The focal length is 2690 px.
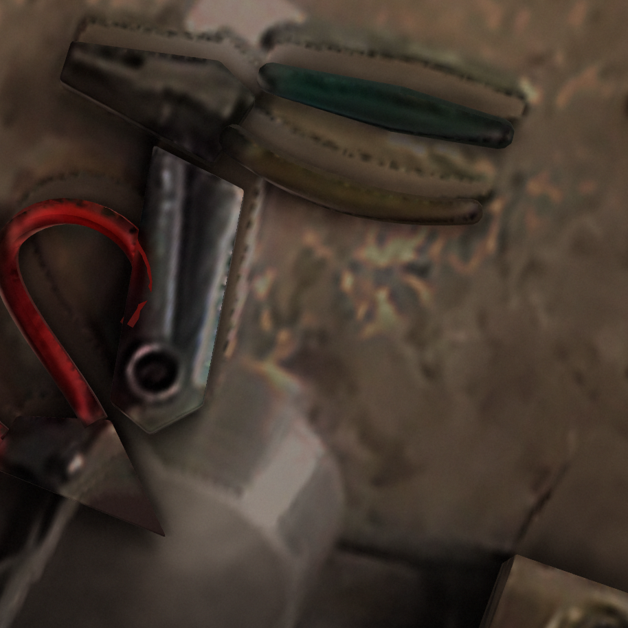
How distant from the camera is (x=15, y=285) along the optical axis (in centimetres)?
102.4

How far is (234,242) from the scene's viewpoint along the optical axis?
103.2cm

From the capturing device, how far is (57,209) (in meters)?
1.028

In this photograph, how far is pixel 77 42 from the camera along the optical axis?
1043mm

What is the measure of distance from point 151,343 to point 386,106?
5.07 inches

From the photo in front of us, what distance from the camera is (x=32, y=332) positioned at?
1.022 m

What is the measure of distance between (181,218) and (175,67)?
60mm

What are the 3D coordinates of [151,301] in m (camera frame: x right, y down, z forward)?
(-0.062, -0.005, 1.024)

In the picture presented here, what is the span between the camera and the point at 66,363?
1.021 metres

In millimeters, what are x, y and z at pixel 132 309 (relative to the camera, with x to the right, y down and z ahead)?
(-69, -2, 1023)

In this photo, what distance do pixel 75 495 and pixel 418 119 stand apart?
7.66 inches

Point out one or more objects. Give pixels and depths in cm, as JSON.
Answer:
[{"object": "red handled shears", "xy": [73, 447], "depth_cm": 101.8}, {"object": "pliers", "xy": [177, 88], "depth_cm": 104.1}]

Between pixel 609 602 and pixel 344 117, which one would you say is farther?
pixel 344 117

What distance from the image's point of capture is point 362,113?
1039 millimetres

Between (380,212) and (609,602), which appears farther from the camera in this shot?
(380,212)

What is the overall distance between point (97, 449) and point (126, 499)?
0.071ft

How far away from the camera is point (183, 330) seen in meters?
1.023
